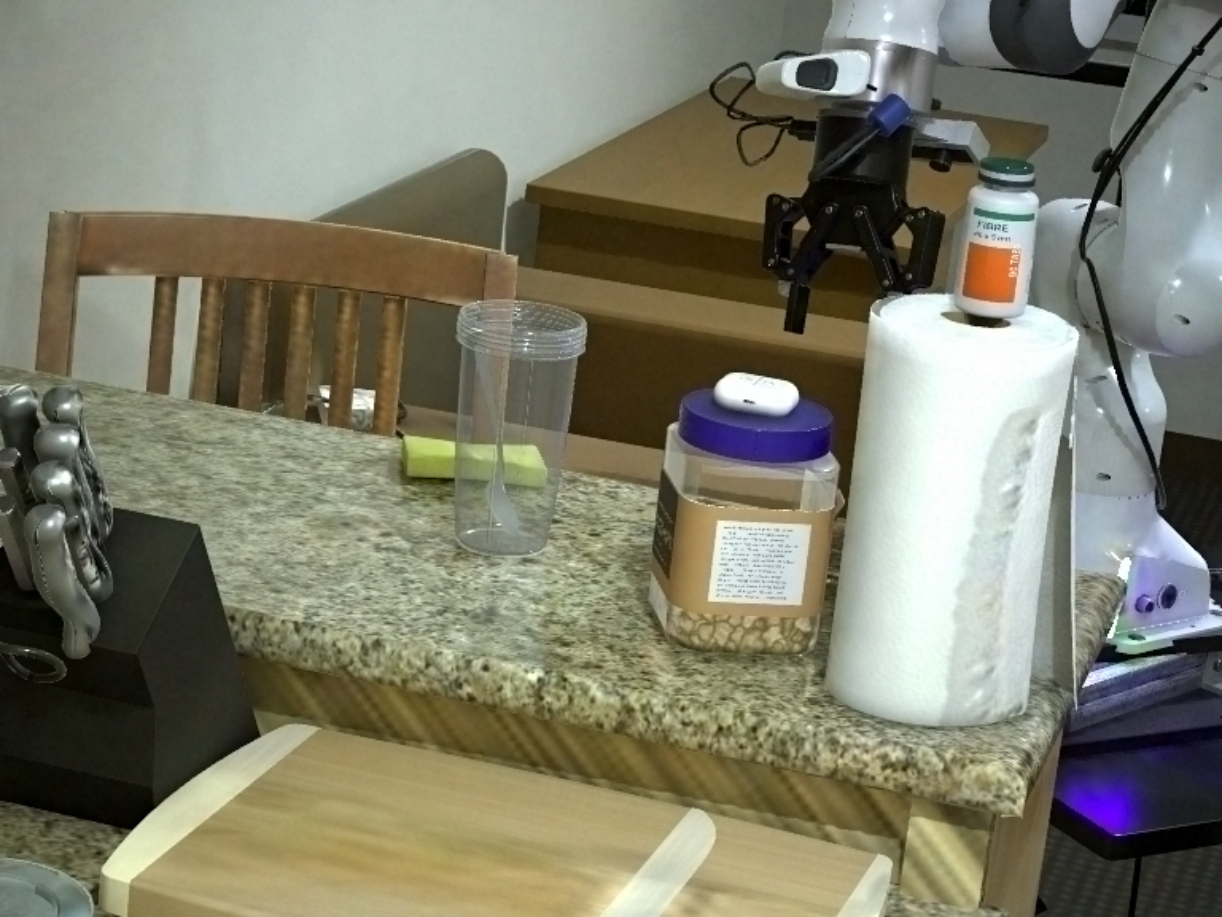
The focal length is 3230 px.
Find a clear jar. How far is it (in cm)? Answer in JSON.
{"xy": [718, 594], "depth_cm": 235.1}
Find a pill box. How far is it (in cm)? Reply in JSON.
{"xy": [732, 395], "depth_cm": 235.7}
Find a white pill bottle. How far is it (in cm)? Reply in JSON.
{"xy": [992, 253], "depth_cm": 225.3}
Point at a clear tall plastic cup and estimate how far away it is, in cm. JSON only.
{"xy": [503, 465], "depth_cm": 250.0}
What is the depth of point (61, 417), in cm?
210.6
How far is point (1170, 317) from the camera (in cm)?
283.0
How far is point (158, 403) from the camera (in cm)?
284.1
